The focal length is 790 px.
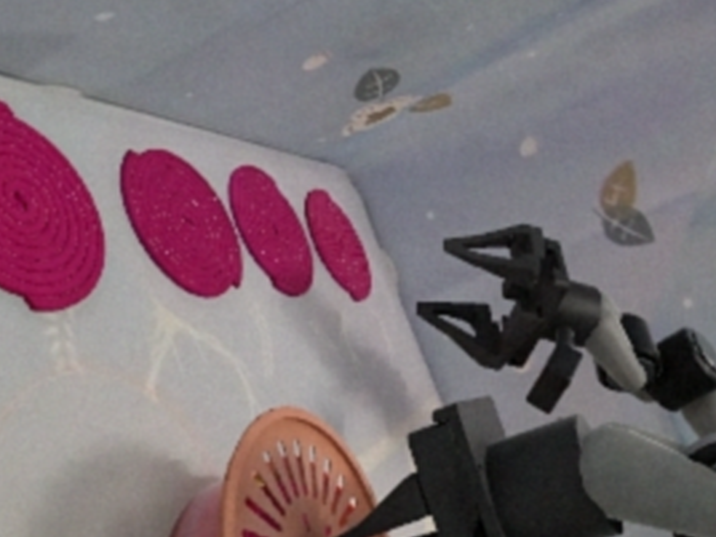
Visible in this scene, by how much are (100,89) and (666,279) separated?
60.7 centimetres

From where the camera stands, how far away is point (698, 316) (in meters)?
0.833

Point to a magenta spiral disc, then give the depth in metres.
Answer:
(177, 196), 0.601 metres

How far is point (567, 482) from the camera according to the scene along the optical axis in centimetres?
33.4

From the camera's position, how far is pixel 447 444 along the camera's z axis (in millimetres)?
353

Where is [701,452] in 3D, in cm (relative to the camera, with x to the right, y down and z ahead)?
(14.3, 7.7, 31.7)

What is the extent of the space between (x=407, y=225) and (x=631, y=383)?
0.367 meters

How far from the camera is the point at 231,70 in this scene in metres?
0.592

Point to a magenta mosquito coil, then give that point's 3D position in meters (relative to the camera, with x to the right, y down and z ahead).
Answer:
(340, 241), at (-0.016, -0.028, 0.850)

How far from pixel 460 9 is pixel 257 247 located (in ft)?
0.845

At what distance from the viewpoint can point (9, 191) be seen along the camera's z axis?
17.71 inches

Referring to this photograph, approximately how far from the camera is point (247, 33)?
54.4 cm

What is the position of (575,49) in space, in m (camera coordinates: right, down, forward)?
(0.240, -0.239, 0.853)

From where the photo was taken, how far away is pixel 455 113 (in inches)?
35.88

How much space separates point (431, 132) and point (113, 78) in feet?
1.526

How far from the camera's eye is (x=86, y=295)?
18.47 inches
